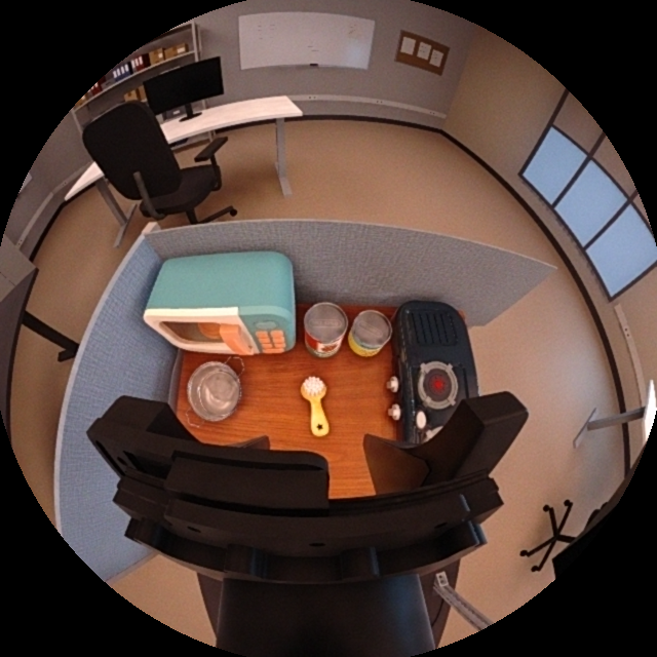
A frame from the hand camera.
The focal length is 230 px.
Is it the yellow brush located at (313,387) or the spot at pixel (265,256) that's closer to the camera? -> spot at pixel (265,256)
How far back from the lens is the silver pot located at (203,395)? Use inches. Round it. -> 14
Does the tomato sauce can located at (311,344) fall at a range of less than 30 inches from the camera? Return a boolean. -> True
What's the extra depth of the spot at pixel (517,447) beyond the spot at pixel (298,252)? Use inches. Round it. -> 26
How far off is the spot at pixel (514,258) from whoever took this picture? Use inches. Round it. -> 12
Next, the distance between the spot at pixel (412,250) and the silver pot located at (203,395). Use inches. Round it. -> 17
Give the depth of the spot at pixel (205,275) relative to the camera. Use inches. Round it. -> 11
